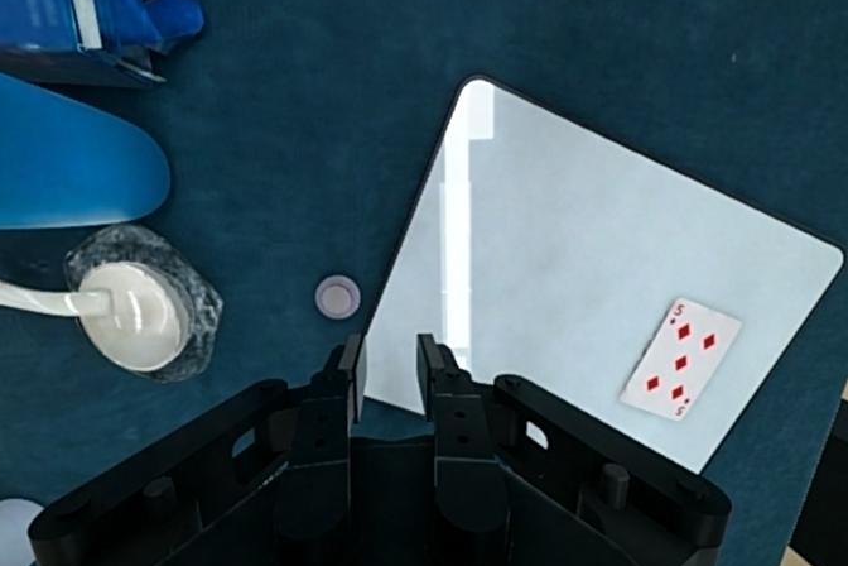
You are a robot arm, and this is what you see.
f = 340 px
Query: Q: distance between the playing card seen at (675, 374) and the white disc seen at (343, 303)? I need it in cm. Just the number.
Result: 25.1
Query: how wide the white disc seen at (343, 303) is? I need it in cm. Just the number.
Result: 3.0
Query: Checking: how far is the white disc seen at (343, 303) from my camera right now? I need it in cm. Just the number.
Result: 22.8
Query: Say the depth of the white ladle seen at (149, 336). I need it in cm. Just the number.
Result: 23.0
